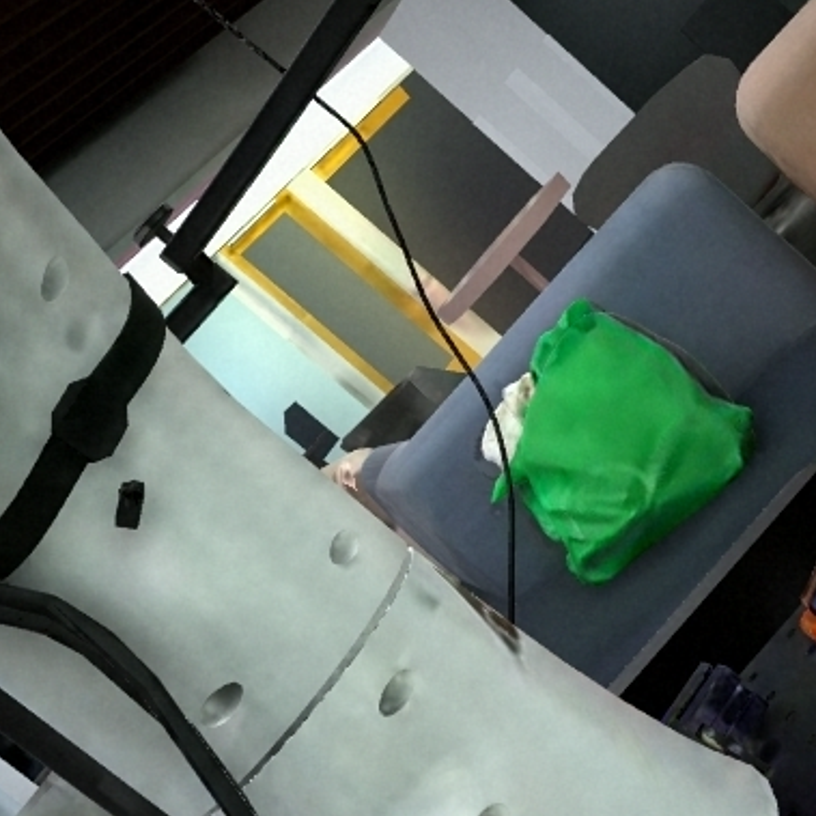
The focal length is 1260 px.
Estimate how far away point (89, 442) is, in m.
0.327
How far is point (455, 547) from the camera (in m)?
2.209
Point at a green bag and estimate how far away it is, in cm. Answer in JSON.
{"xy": [586, 461], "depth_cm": 187.7}
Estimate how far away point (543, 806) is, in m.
0.354
